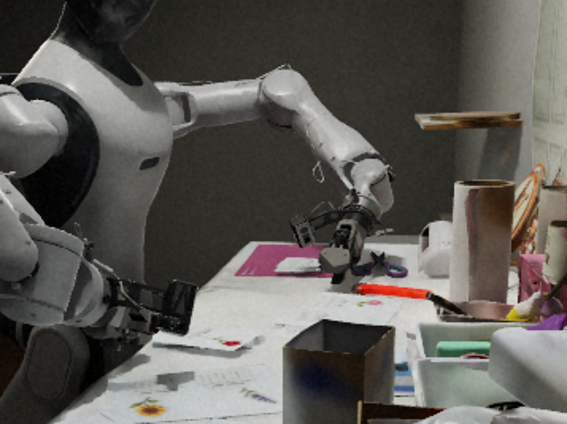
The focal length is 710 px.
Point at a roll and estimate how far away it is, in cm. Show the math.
Position in the image: (493, 232)
Endpoints: (451, 239), (511, 242)
Span in pixels = √((511 − 451)² + (242 − 239)²) = 60 px
Real span ≈ 9.1 cm
Depth = focal length × real span ÷ span in pixels = 710 × 9.1 ÷ 60 = 107.7 cm
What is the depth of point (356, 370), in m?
0.69
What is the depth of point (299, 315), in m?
1.21
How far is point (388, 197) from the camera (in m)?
1.48
